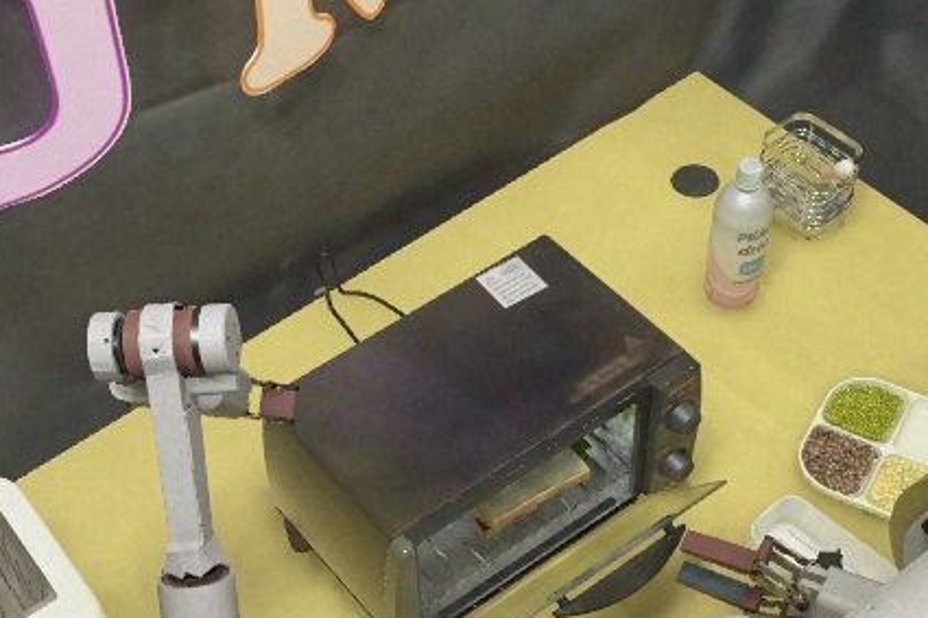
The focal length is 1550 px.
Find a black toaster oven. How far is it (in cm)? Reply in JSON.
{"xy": [525, 374], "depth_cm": 146.8}
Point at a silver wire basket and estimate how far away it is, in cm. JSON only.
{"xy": [802, 208], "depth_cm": 186.9}
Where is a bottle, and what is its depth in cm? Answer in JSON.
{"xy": [741, 210], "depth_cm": 166.2}
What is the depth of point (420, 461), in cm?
141.0
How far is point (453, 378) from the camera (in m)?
1.47
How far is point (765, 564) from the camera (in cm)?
127.8
